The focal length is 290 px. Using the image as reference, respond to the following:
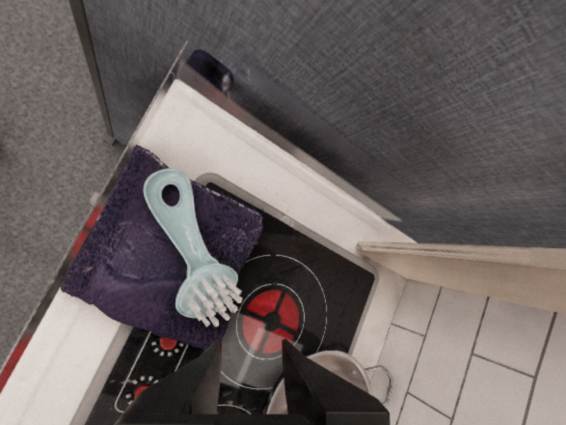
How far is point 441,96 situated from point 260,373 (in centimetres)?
25.9

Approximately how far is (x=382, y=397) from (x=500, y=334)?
11.1 centimetres

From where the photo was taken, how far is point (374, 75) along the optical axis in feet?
0.822

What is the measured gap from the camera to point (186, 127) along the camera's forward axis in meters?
0.207

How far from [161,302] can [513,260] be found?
0.204 m

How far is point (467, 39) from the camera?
20.1cm

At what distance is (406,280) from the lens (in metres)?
0.309

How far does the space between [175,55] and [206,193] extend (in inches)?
8.47

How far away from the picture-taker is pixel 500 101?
0.769 ft

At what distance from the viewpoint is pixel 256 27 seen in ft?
0.806

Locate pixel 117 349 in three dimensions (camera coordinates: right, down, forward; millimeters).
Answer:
(-112, 90, 172)

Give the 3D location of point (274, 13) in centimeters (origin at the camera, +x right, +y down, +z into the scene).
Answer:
(-1.1, -15.0, 22.8)

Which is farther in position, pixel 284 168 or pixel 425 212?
pixel 425 212

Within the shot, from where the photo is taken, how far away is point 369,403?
3.77 inches

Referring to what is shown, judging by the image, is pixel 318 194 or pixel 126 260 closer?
pixel 126 260

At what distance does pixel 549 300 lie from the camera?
0.647 feet

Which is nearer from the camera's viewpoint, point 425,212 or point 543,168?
point 543,168

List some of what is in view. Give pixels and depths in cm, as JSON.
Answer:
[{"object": "light blue brush", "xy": [199, 284], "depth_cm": 16.9}]
